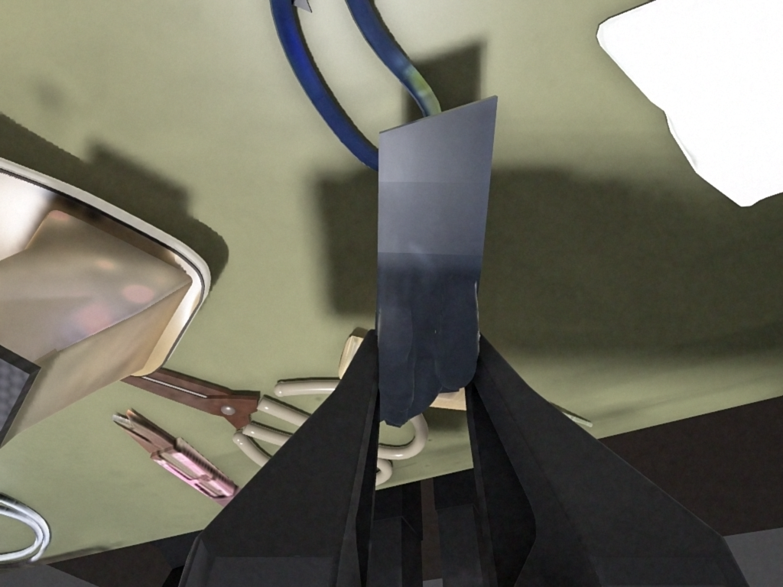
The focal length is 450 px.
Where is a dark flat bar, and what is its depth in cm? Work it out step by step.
Location: (421, 245)
Edges: (377, 256), (481, 263)
Apparent size = sqrt((481 - 377)**2 + (263 - 256)**2) = 104 px
True size ~ 2.5 cm
Depth = focal length * true size / apparent size = 450 * 2.5 / 104 = 10.8 cm
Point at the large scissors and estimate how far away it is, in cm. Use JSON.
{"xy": [225, 399], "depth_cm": 24.6}
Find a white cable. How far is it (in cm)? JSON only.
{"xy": [37, 520], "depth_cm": 34.8}
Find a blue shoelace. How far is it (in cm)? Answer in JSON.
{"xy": [289, 31], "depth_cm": 13.2}
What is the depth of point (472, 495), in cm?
56.2
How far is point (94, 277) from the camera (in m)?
0.14
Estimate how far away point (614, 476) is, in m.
0.07
